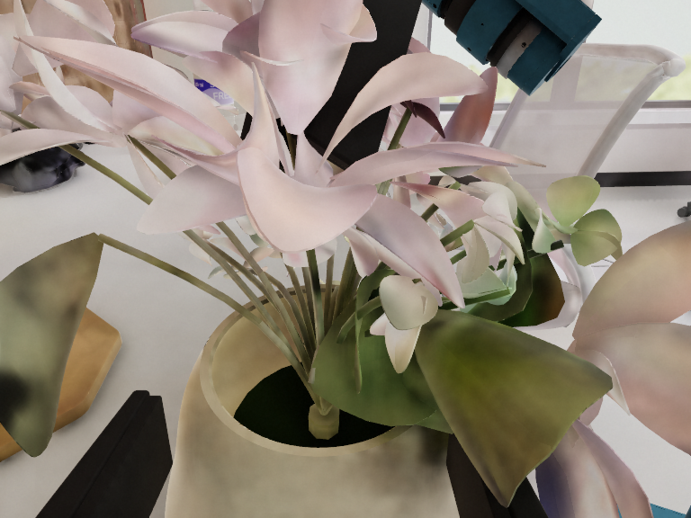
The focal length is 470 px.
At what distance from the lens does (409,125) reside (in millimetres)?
142

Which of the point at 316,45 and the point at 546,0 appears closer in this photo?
the point at 316,45

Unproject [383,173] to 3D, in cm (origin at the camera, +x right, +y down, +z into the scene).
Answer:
(0.6, -1.4, 7.7)

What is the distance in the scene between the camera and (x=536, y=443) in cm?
6.1

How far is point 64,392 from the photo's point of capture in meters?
0.254

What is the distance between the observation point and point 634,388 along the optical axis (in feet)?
0.307

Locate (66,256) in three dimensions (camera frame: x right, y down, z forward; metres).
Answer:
(-0.069, -0.001, 0.117)

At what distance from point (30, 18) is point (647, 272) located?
6.47 inches

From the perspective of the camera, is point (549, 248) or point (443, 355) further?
point (549, 248)

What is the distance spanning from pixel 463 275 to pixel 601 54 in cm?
112.5

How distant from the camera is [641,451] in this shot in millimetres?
1142

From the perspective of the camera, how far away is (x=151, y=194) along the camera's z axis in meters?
0.148

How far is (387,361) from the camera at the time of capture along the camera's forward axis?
0.118 meters

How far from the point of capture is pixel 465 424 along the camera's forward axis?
0.269 feet

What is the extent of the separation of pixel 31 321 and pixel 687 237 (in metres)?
0.143

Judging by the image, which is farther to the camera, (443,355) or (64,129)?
(64,129)

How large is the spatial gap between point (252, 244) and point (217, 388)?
0.934 ft
